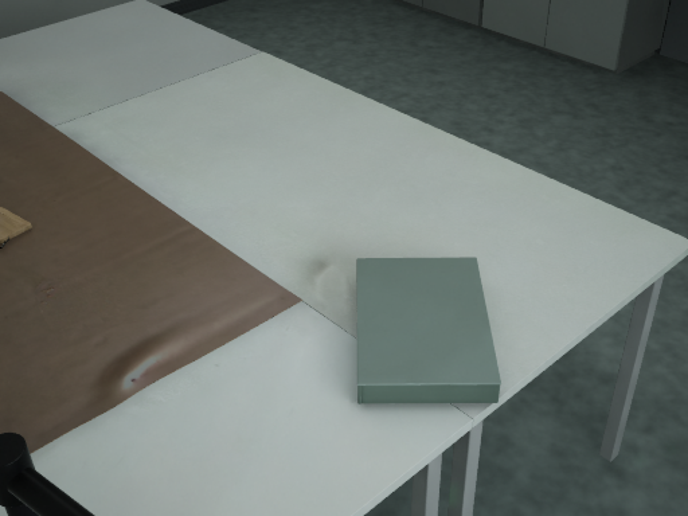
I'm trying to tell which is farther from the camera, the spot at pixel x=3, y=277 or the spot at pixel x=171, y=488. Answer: spot at pixel x=3, y=277
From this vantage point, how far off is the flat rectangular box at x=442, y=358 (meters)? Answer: 1.59
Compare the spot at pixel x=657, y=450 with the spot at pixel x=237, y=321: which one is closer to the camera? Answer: spot at pixel x=237, y=321
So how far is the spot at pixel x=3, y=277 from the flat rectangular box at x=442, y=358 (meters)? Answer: 1.02
